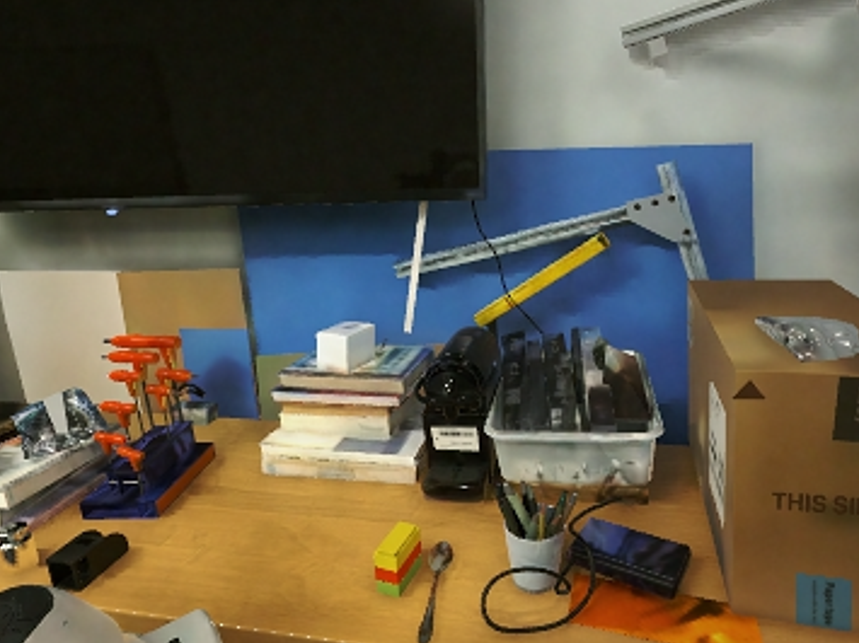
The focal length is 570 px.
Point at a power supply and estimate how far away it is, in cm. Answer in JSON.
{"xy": [669, 559], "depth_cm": 72.2}
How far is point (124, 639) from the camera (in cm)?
48.0
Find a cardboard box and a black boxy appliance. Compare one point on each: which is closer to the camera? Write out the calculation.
Cardboard box: at (857, 436), depth ≈ 58.4 cm
Black boxy appliance: at (460, 477), depth ≈ 90.4 cm
Compare the depths: 58.4 < 90.4
Closer: cardboard box
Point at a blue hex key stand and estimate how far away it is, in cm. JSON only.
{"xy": [187, 460], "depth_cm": 100.0}
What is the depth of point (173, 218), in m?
1.506
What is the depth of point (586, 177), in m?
1.267
